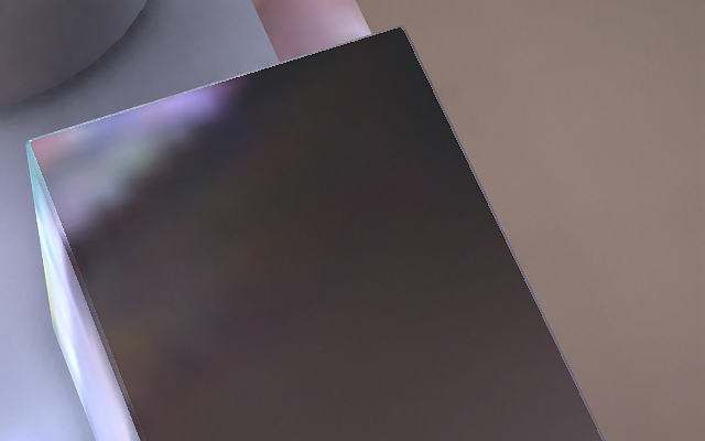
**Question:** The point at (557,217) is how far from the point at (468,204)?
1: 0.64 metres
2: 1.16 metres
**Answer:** 1

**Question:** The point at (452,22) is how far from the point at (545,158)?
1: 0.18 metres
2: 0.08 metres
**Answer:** 2

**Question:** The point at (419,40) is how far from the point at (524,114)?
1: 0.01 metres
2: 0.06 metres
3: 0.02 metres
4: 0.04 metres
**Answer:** 2

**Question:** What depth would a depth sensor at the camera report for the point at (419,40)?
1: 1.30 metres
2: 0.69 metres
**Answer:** 1

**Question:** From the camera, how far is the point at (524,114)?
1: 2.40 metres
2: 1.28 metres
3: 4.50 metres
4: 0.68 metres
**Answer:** 2

